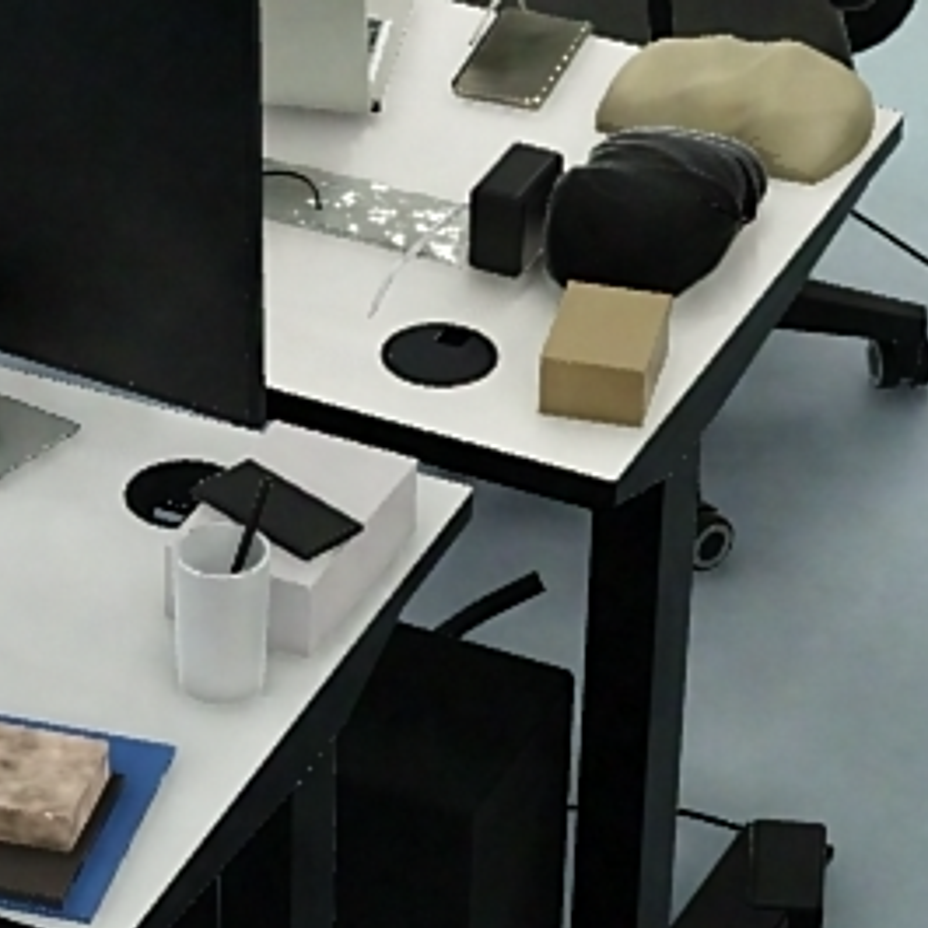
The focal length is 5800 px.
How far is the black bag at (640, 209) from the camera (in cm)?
466.2
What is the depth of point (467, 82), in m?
4.756
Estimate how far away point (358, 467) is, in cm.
418.5
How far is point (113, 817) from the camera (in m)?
3.934
